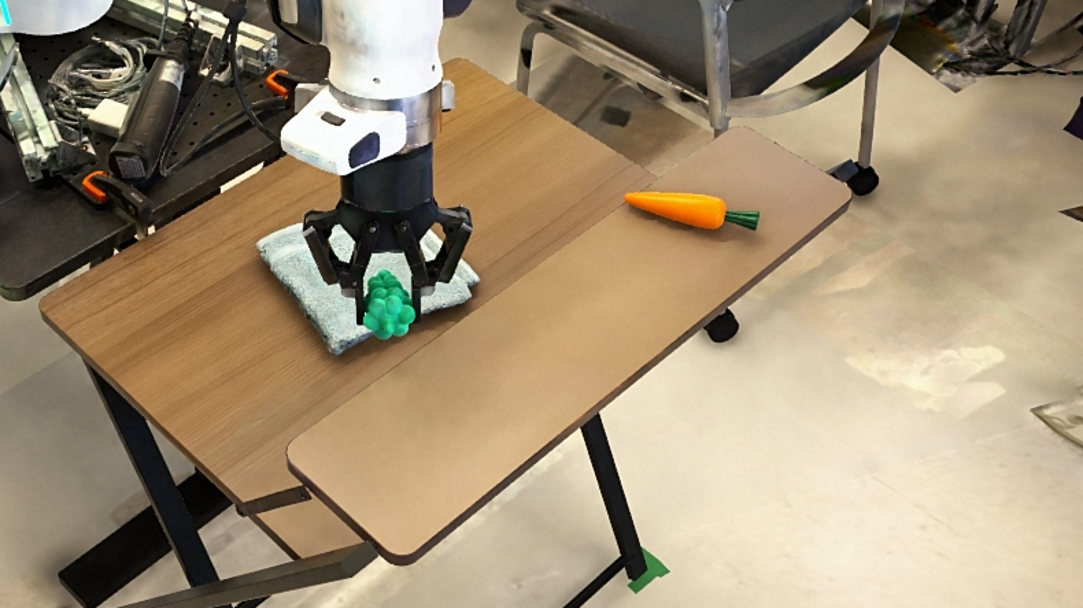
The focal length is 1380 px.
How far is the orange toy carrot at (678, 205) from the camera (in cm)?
129.8
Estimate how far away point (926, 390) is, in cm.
227.5
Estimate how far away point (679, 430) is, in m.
2.21
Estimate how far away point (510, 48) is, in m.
2.93
